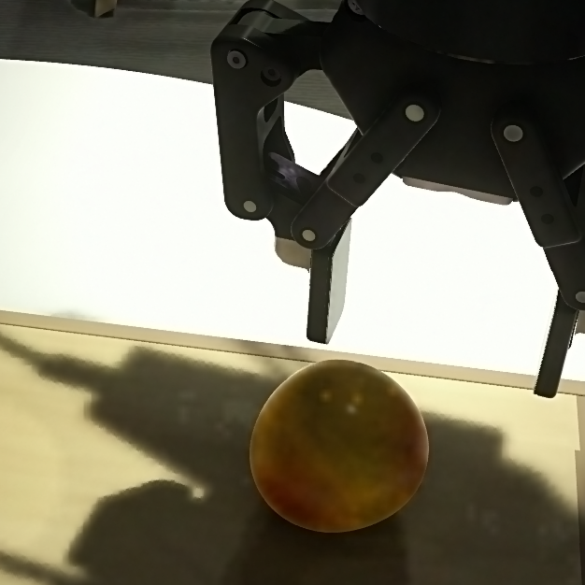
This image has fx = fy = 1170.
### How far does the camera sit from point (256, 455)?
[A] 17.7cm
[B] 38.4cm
B

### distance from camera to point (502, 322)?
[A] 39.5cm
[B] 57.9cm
B

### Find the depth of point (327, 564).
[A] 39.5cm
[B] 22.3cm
A

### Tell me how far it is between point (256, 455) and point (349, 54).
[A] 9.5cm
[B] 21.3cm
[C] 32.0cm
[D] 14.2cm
D

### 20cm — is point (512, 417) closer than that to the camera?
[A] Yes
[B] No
B

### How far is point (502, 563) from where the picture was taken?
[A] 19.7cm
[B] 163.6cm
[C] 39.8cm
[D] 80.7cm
C

